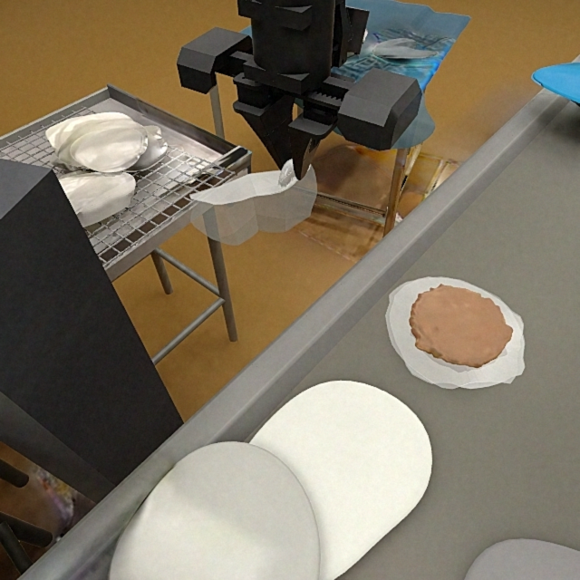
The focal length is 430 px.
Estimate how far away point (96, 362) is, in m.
0.445
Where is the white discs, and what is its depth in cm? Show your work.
Position in the image: (116, 158)
Endpoints: (71, 154), (141, 147)
Size in pixels = sqrt((141 - 71)^2 + (154 - 147)^2) = 70 px
Actual size ≈ 11.5 cm
Distance from the camera = focal length * actual size / size in pixels = 430 * 11.5 / 70 = 70.6 cm
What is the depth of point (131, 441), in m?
0.563
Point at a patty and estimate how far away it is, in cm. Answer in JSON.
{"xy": [443, 321], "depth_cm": 41.5}
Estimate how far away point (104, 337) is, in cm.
45.0
